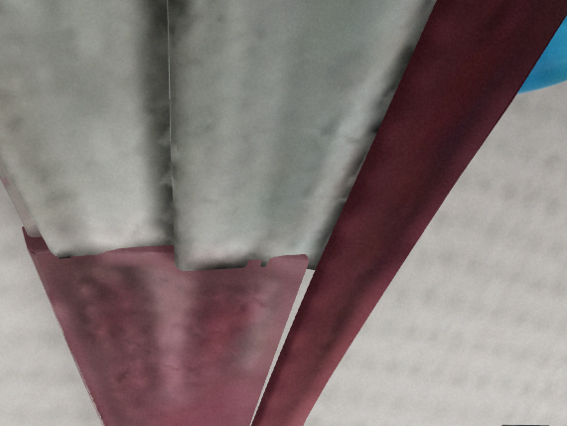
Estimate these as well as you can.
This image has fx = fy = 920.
depth at the point at (149, 360)	20 cm.
the point at (366, 94) or the point at (307, 297) in front	The point at (366, 94).
distance from the point at (89, 220) to the point at (251, 276)	3 cm.
